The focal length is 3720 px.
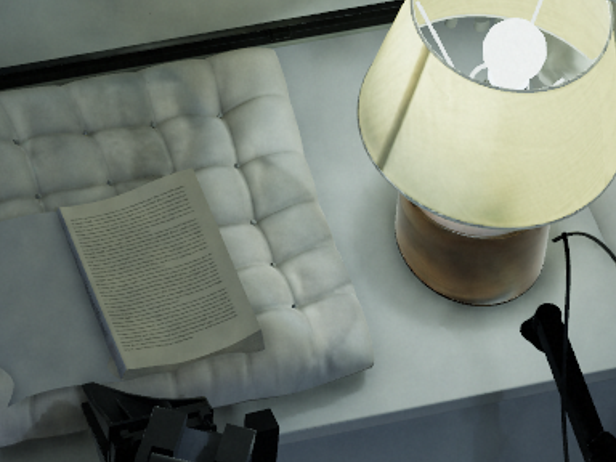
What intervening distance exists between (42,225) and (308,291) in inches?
10.57

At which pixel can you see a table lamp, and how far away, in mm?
(486, 153), 3481 mm

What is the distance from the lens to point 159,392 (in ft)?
11.63

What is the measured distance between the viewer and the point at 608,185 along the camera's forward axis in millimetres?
3588

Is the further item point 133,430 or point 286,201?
point 286,201

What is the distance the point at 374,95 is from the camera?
3568 mm

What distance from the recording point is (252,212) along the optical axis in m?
3.70

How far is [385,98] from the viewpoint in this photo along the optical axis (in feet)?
11.62

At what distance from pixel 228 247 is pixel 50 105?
0.806ft

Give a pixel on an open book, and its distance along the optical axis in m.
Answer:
[164, 252], 3.620 m

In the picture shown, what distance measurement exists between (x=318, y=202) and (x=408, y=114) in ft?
0.80

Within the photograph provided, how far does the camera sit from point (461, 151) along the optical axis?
348.9 centimetres

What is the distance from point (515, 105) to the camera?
343.9 centimetres

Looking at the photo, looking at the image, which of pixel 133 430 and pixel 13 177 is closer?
pixel 133 430

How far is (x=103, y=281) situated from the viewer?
3.59m

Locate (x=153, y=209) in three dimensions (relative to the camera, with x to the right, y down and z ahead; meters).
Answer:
(-0.152, -0.021, 3.647)

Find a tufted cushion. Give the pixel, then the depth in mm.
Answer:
(255, 214), 3698 mm

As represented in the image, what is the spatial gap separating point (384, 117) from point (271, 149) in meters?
0.22

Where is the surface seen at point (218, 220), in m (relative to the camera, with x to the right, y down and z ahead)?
(-0.088, -0.010, 3.681)
